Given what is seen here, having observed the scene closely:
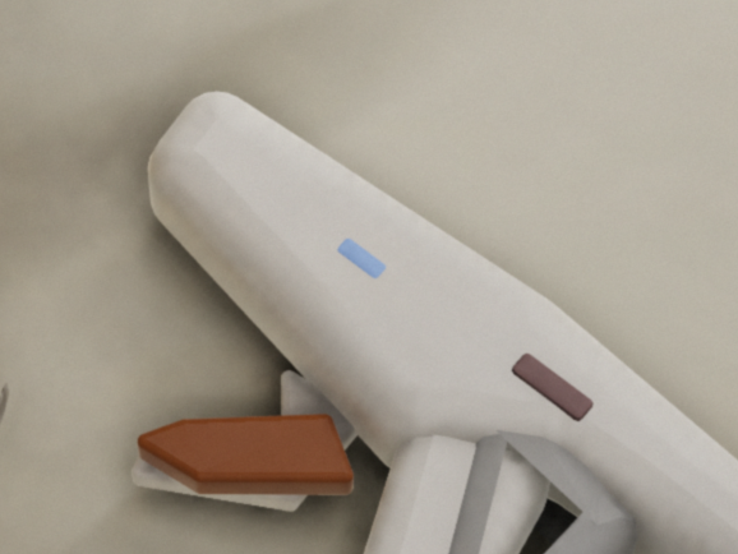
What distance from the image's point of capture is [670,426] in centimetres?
57.2

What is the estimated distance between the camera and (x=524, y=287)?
58.6cm

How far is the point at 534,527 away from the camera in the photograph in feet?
1.96

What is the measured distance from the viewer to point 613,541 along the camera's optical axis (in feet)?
1.86

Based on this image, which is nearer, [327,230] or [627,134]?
[327,230]

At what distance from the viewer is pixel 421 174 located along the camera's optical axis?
0.63 metres

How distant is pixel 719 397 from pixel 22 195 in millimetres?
142

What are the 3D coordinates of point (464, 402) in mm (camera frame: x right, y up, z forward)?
(17, -23, 573)

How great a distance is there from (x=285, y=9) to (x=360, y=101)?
2.6 cm

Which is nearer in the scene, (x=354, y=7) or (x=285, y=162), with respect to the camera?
(x=285, y=162)

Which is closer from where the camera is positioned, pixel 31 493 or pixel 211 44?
pixel 31 493

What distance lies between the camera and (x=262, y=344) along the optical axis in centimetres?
61.2

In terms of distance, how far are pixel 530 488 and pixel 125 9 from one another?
5.52 inches

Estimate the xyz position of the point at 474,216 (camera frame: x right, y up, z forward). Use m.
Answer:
(0.021, 0.012, 0.624)

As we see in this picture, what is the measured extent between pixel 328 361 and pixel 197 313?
4.4 centimetres

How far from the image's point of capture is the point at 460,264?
0.58 meters

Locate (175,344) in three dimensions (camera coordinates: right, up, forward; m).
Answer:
(-0.037, -0.013, 0.612)

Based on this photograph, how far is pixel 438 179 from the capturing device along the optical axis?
2.059 feet

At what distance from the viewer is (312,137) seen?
631 millimetres
